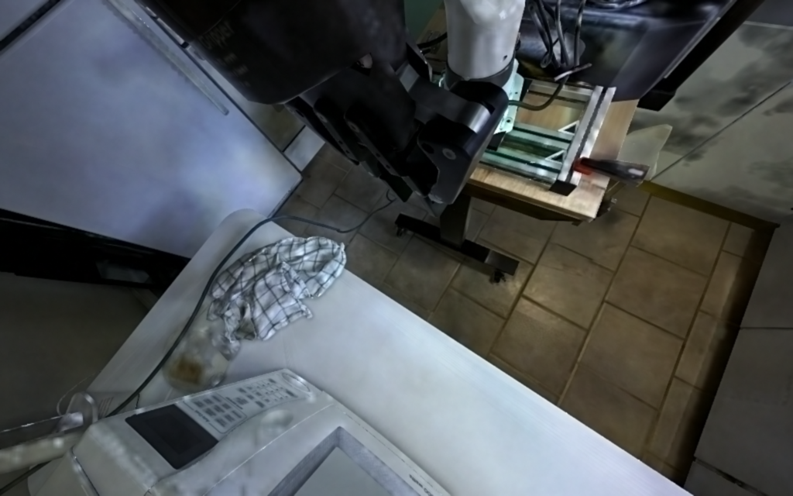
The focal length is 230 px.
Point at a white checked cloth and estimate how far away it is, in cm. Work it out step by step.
Position in the image: (267, 295)
Endpoints: (208, 320), (345, 252)
Size in pixels = sqrt((345 - 208)^2 + (320 - 252)^2) = 153 px
Physical size: about 36.5 cm
Depth = focal length * physical size / size in pixels = 230 * 36.5 / 153 = 54.9 cm
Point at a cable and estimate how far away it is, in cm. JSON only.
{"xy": [179, 337], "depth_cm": 54.5}
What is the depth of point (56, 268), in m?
1.054
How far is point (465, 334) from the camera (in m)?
1.139
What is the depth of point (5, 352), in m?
0.786
